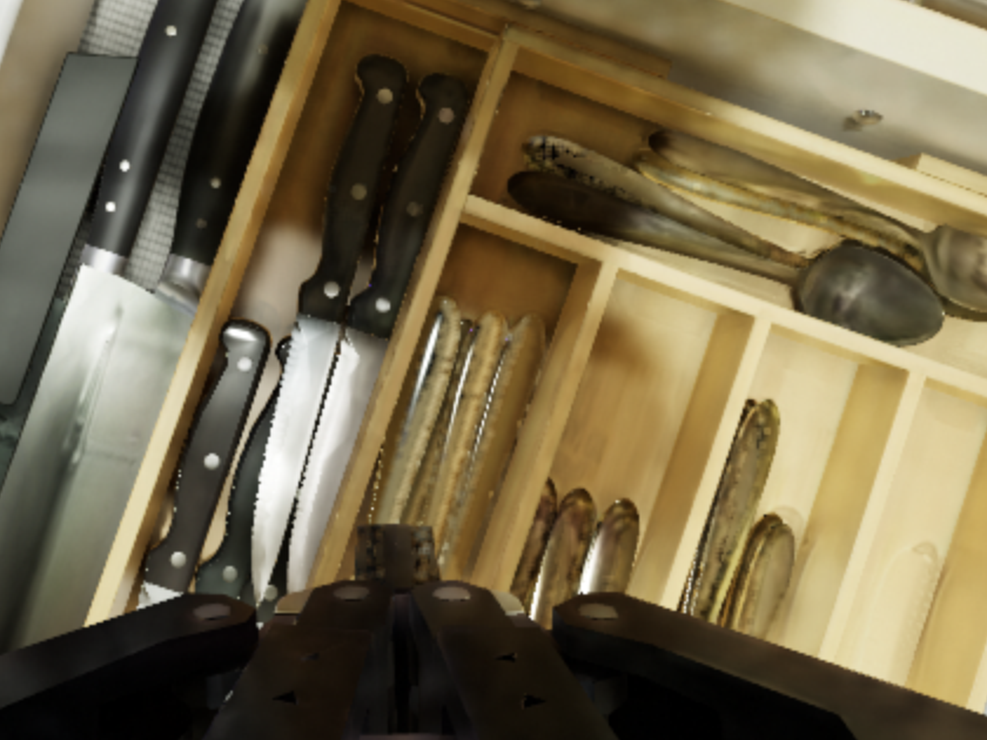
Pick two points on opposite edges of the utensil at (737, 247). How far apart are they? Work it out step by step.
Real size: about 16.7 cm
Edges: (522, 171), (944, 320)
Size in pixels = sqrt((944 - 522)^2 + (320 - 171)^2) = 448 px
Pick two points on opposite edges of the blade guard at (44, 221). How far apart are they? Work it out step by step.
Real size: about 2.5 cm
Edges: (12, 210), (77, 233)
Size in pixels = sqrt((77 - 12)^2 + (233 - 210)^2) = 69 px
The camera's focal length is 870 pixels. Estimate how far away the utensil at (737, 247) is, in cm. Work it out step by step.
Depth = focal length * real size / size in pixels = 870 * 16.7 / 448 = 32.4 cm
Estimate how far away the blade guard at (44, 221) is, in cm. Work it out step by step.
Depth = focal length * real size / size in pixels = 870 * 2.5 / 69 = 31.5 cm
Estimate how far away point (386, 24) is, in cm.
34.9
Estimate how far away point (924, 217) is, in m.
0.343
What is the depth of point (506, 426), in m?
0.331
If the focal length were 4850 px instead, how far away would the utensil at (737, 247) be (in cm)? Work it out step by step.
Depth = focal length * real size / size in pixels = 4850 * 16.7 / 448 = 180.8 cm
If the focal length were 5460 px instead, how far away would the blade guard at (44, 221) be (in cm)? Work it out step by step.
Depth = focal length * real size / size in pixels = 5460 * 2.5 / 69 = 197.8 cm
